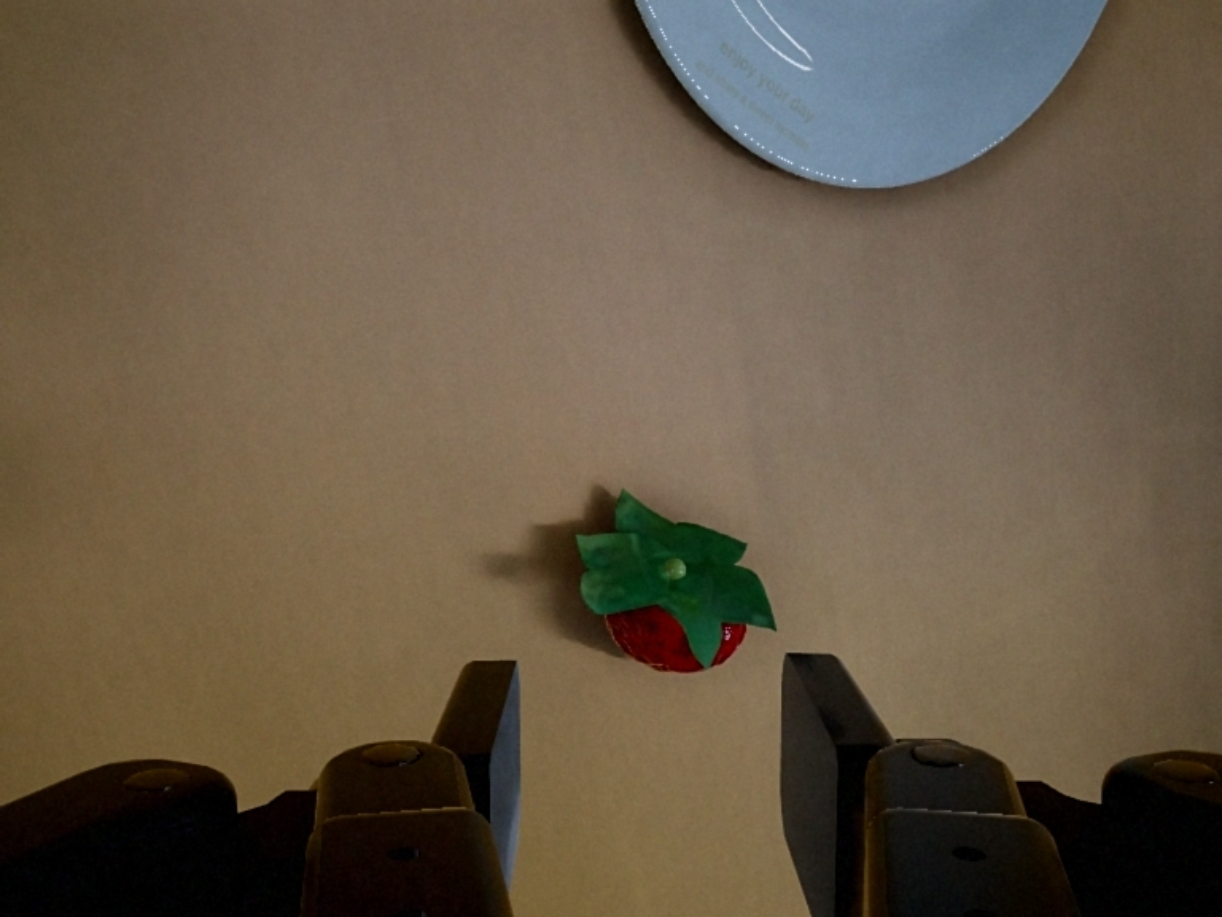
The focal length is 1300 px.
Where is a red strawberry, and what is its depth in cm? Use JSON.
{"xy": [683, 586], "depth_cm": 29.3}
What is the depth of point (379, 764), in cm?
10.9
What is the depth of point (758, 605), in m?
0.294
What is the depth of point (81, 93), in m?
0.230
